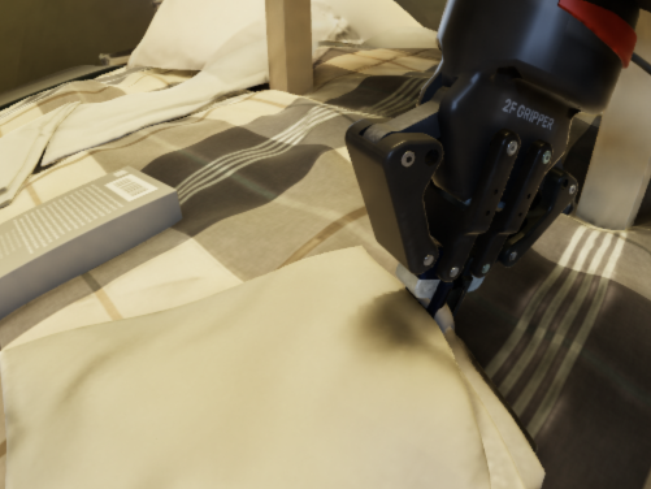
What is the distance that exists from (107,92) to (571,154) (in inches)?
28.49

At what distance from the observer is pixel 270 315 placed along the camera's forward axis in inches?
7.70

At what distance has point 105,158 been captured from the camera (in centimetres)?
42.1

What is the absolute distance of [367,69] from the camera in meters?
0.667

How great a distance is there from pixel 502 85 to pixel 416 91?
1.450 ft

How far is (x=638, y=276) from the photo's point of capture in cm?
23.6

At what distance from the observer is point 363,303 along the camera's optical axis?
0.186m

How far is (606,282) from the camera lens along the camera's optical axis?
226 millimetres

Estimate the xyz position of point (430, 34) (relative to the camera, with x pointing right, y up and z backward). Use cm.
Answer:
(24.6, 50.9, -92.3)

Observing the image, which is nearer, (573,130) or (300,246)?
(300,246)

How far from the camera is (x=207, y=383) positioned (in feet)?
0.518

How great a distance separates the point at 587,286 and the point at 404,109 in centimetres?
35.8

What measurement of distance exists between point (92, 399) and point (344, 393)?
10.2 cm

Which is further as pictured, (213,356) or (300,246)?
(300,246)

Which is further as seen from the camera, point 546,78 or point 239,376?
point 239,376

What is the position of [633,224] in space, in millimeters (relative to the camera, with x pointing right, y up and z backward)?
(296, 25, -337)

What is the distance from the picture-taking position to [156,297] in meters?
0.244
